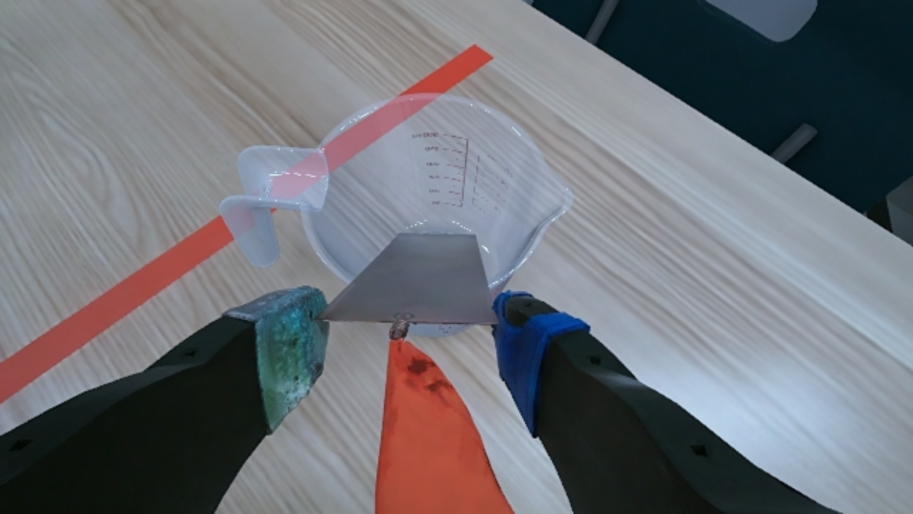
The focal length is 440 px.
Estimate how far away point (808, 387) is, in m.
0.220
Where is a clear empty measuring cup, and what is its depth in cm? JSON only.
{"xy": [430, 154], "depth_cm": 21.2}
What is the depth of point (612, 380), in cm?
7.1
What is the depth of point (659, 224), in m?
0.260
